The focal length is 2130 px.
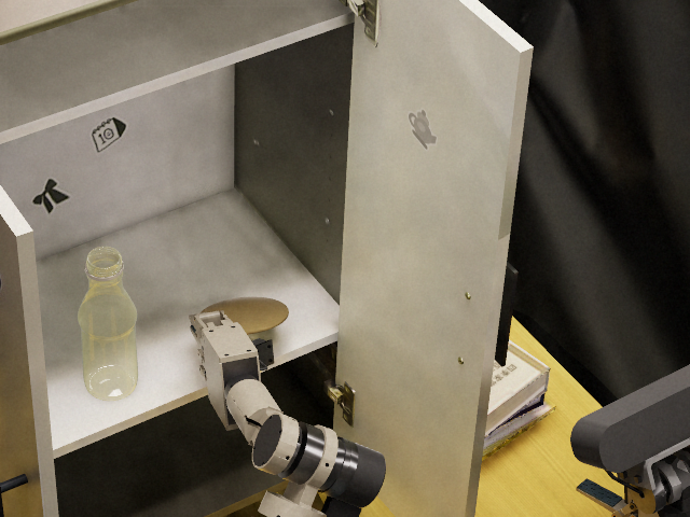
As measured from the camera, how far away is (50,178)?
2374 millimetres

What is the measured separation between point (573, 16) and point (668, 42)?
240mm

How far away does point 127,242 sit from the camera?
2.47 m

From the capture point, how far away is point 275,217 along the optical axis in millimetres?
2471

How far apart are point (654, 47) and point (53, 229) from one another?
34.47 inches

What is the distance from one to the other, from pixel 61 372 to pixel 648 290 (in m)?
1.08

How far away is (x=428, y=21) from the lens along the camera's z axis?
195.9 centimetres

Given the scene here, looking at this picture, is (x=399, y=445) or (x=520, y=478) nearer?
(x=399, y=445)

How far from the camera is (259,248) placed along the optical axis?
8.096 ft

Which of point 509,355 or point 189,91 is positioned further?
point 509,355

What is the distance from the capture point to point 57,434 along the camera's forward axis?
224.2 centimetres

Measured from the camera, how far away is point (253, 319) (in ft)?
7.54

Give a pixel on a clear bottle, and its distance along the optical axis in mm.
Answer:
(106,382), 2256 mm

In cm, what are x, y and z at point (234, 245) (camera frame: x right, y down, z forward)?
(-12.8, -1.6, 247.0)

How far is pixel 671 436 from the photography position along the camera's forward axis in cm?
179.4

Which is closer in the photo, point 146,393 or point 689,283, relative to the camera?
point 146,393

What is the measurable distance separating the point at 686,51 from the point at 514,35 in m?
0.97

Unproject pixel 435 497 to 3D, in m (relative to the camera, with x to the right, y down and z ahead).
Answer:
(0.098, 0.260, 2.317)
